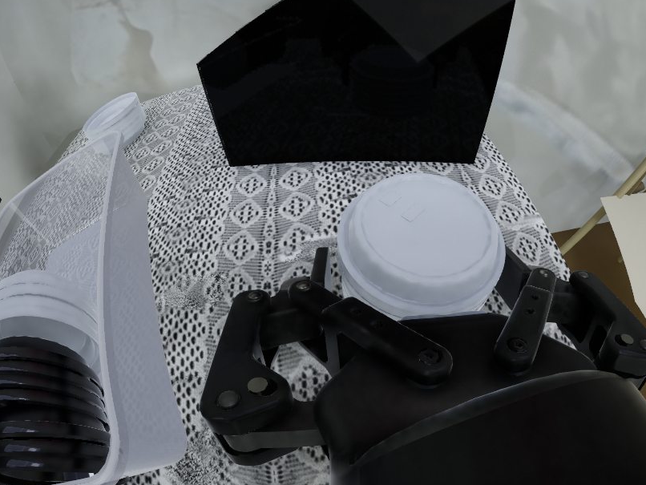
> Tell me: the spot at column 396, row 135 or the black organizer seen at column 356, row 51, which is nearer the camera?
The black organizer seen at column 356, row 51.
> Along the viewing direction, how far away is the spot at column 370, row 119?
20.8 cm.
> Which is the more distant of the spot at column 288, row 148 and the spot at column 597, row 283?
The spot at column 288, row 148.
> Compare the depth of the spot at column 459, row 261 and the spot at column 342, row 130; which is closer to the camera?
The spot at column 459, row 261.
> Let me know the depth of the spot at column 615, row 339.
6.3 cm.
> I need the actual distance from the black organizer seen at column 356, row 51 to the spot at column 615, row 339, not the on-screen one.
19.7 cm.
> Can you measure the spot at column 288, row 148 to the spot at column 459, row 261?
16.7 cm.
